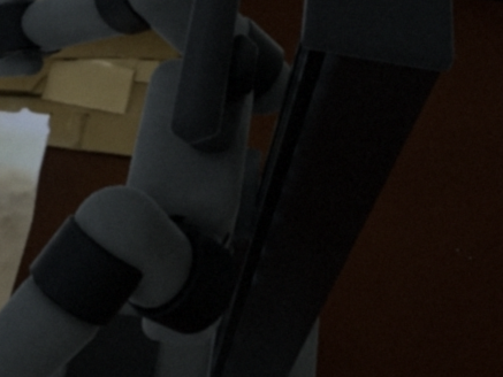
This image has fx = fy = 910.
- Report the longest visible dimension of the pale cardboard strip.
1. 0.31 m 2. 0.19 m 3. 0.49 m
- 2
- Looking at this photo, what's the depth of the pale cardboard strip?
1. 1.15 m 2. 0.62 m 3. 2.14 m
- 3
